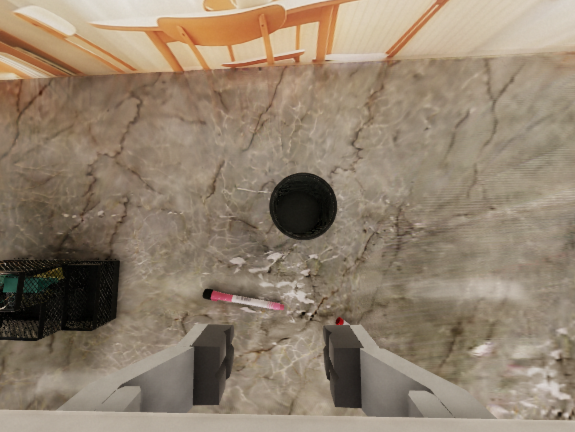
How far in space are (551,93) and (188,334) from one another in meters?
0.669

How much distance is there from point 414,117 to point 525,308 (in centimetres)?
38.4

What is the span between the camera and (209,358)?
61mm

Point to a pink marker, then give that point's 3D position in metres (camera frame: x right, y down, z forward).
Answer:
(255, 303), at (-0.056, 0.147, 0.325)

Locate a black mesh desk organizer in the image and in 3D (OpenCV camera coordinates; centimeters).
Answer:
[89,280], at (-35.3, 11.3, 32.9)

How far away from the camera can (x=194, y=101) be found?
1.172 ft

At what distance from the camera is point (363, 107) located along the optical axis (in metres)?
0.364

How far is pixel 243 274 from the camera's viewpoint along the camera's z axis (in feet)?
1.114

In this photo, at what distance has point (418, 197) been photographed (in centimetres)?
35.6

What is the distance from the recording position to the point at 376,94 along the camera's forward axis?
366mm

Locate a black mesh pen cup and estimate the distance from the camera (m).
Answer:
(303, 203), 0.348 m

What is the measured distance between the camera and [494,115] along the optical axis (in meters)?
0.369

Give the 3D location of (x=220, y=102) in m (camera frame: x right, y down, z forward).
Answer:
(-0.130, -0.219, 0.358)

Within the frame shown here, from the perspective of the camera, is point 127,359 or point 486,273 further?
point 486,273

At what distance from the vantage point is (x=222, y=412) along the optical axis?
0.325 m

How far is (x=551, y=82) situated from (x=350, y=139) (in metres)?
0.395

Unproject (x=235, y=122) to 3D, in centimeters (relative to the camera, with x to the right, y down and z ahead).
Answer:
(-10.0, -17.8, 35.7)

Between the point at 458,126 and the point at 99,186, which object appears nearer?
the point at 99,186

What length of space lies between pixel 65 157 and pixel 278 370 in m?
0.551
